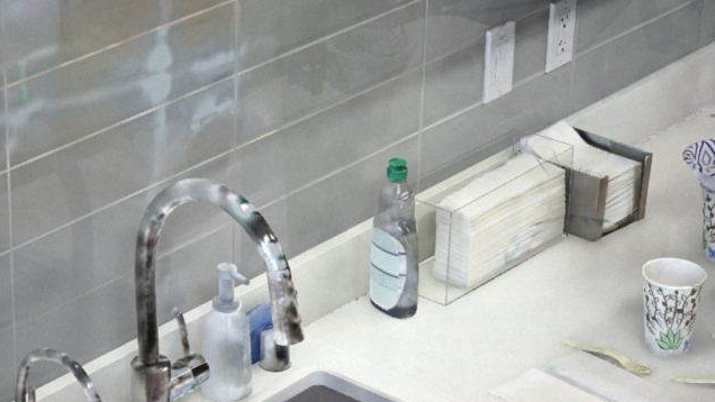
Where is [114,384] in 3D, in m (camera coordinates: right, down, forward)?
(-0.306, 0.231, 2.847)

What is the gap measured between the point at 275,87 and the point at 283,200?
6.80 inches

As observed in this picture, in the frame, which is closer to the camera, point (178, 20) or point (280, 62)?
point (178, 20)

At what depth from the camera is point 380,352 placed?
3.090m

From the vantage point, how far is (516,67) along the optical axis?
11.242 feet

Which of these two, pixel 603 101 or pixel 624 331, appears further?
pixel 603 101

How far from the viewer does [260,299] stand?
9.985 feet

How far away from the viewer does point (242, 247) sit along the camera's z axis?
3.009 m

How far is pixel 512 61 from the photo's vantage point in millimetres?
3398

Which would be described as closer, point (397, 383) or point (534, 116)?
point (397, 383)

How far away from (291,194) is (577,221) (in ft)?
1.829

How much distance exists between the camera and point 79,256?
9.025ft

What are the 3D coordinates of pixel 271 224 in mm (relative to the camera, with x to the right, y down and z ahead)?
(-116, 31, 3046)

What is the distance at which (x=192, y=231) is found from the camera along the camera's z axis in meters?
2.914

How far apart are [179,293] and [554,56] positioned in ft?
2.787

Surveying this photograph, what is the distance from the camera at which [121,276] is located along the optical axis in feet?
9.274

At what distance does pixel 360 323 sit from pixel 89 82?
2.171 feet
